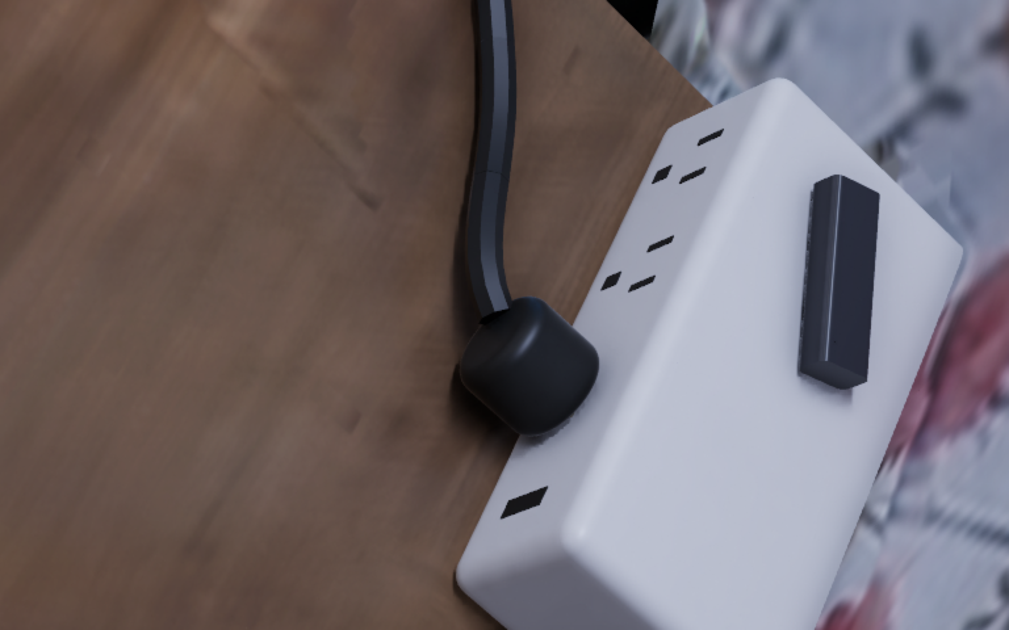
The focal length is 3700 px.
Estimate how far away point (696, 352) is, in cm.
78.6
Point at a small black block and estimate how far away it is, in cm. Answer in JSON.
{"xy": [841, 297], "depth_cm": 80.5}
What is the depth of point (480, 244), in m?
0.794
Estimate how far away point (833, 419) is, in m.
0.807
